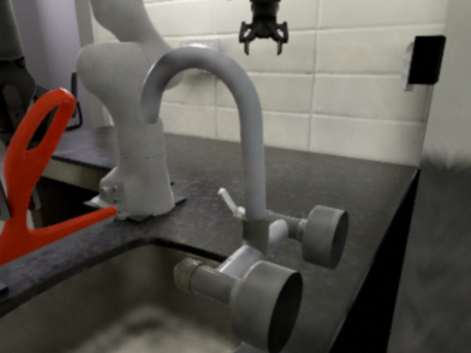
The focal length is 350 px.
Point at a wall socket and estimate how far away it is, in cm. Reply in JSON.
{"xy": [407, 66], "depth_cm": 65.0}
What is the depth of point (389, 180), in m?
1.09
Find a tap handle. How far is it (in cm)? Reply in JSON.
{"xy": [224, 197], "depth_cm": 45.1}
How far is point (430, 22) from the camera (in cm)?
109.0
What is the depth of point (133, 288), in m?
0.80
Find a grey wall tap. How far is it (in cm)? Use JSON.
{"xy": [254, 280], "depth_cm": 28.8}
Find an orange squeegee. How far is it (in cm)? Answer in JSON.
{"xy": [30, 167], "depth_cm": 27.4}
